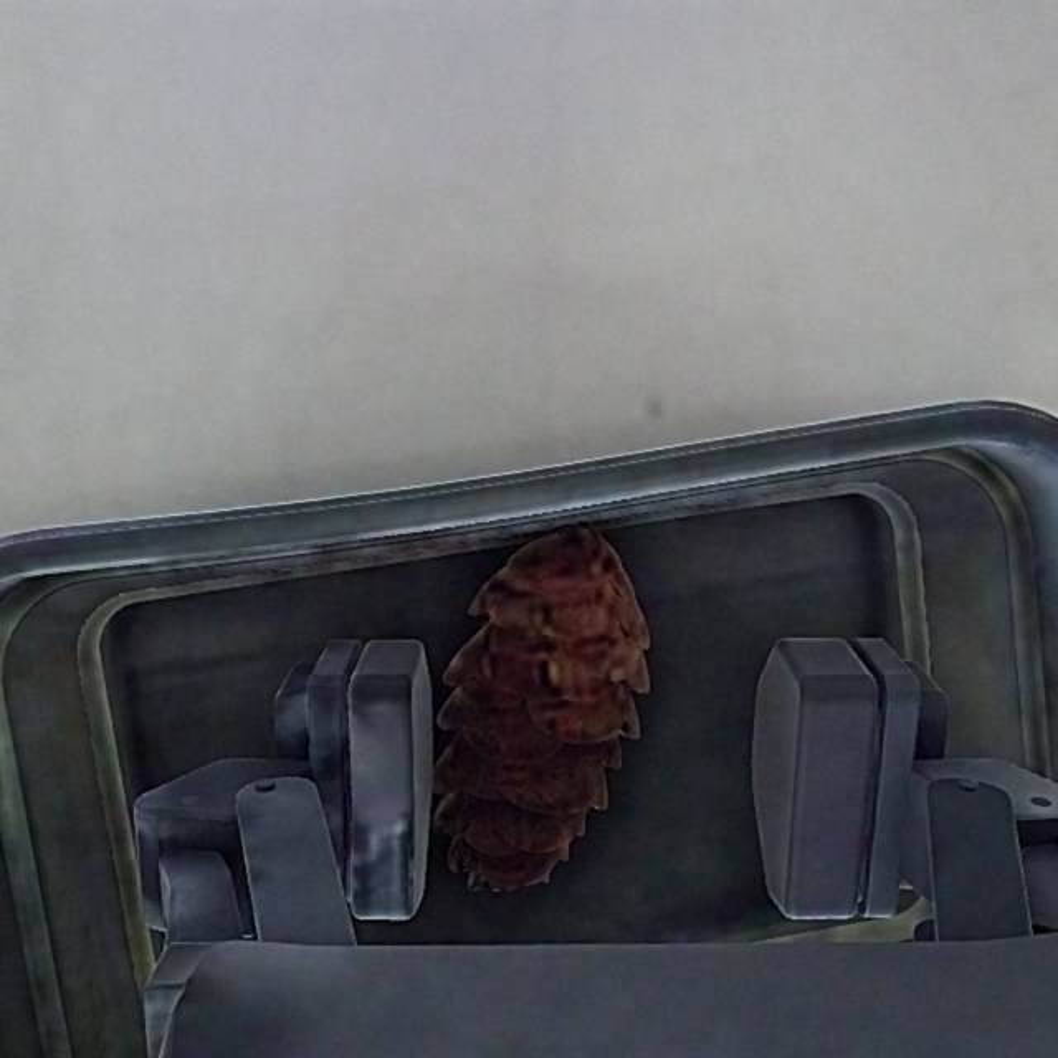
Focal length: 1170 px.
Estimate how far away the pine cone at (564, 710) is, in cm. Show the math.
True size: about 3.2 cm
Edge pixels: (453, 694), (639, 722)
Apparent size = sqrt((639 - 453)^2 + (722 - 694)^2) = 188 px
Distance from the camera = focal length * true size / apparent size = 1170 * 3.2 / 188 = 19.9 cm
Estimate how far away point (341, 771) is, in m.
0.157
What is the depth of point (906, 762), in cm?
15.7
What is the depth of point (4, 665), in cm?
17.0
